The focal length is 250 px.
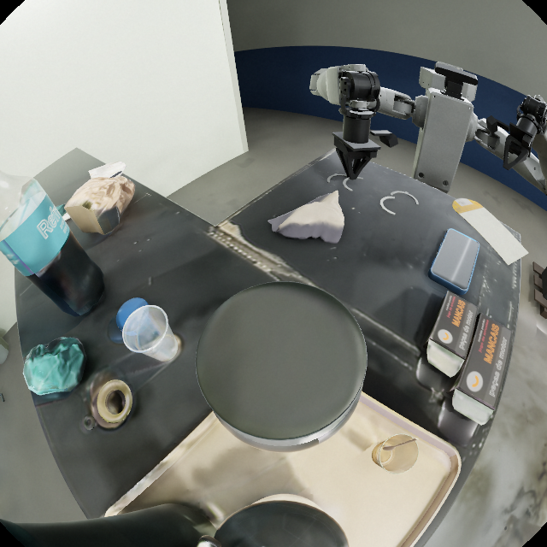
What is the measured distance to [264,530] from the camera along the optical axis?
4.79 inches

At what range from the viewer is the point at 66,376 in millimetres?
285

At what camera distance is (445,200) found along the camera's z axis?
0.52 m

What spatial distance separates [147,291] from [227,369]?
352 mm

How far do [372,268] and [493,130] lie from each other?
21.11 inches

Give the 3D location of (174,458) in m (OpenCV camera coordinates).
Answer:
(-0.117, 0.219, 0.230)

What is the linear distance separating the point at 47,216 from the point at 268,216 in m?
0.41

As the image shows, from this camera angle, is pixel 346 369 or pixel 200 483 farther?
pixel 200 483

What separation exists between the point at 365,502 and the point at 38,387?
1.639 ft

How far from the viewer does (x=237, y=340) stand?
0.425 feet

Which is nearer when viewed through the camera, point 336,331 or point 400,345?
point 336,331

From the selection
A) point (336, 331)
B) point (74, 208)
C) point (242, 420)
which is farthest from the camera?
point (74, 208)

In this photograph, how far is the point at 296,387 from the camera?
0.365 feet

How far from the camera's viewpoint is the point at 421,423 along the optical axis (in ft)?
0.78

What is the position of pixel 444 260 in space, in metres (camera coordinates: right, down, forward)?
(0.307, -0.024, 0.384)

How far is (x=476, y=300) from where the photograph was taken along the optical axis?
0.34 meters

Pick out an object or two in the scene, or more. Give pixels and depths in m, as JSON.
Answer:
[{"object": "crumpled teal rag", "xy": [56, 368], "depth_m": 0.283}, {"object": "large cola bottle", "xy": [74, 273], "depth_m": 0.324}, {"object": "crumpled brown paper bag", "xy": [95, 209], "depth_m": 0.436}]

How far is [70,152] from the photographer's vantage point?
1.31m
